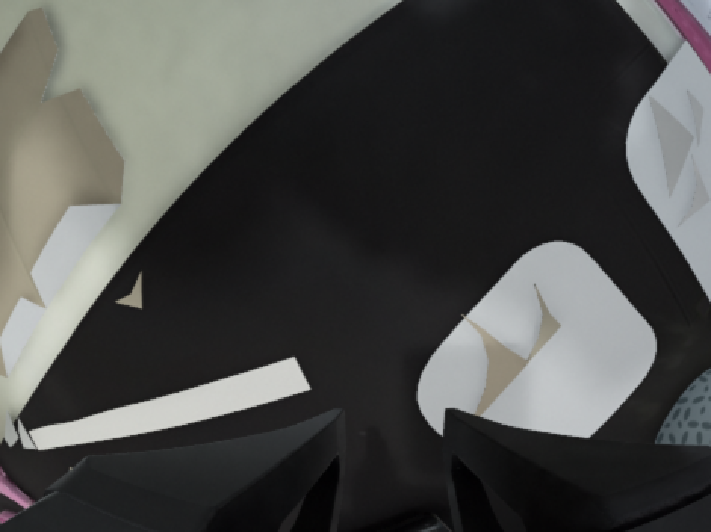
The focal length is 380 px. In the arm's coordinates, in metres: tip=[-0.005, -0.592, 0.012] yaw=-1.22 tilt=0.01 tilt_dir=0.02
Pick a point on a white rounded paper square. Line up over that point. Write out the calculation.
White rounded paper square: at (572, 402)
Where the gripper would land: (392, 379)
Error right in the picture: about 0.073 m
Error up in the picture: about -0.016 m
Picture right, in the arm's axes = (cos(yaw), sin(yaw)) = (cos(-1.22), sin(-1.22)) = (0.344, -0.939)
Picture up, in the arm's axes = (-sin(yaw), cos(yaw)) = (0.939, 0.344)
Move = error right * picture right + error up * picture up = 0.073 * (0.344, -0.939) + (-0.016) * (0.939, 0.344) = (0.010, -0.074) m
Target = tip + move = (-0.005, -0.592) + (0.010, -0.074) = (0.005, -0.666) m
Length of the move = sqrt(0.010^2 + (-0.074)^2) = 0.075 m
Lined up before moving (within 0.02 m)? 0.075 >= 0.02, so no
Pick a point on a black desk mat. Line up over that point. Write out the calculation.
Black desk mat: at (294, 239)
Where the gripper would land: (392, 379)
Error right in the picture: about -0.034 m
Error up in the picture: about 0.052 m
Picture right, in the arm's axes = (cos(yaw), sin(yaw)) = (cos(-1.22), sin(-1.22)) = (0.344, -0.939)
Picture up, in the arm's axes = (-sin(yaw), cos(yaw)) = (0.939, 0.344)
Move = error right * picture right + error up * picture up = -0.034 * (0.344, -0.939) + 0.052 * (0.939, 0.344) = (0.037, 0.050) m
Target = tip + move = (-0.005, -0.592) + (0.037, 0.050) = (0.032, -0.542) m
Length of the move = sqrt(0.037^2 + 0.050^2) = 0.062 m
Lined up before moving (within 0.02 m)? 0.062 >= 0.02, so no
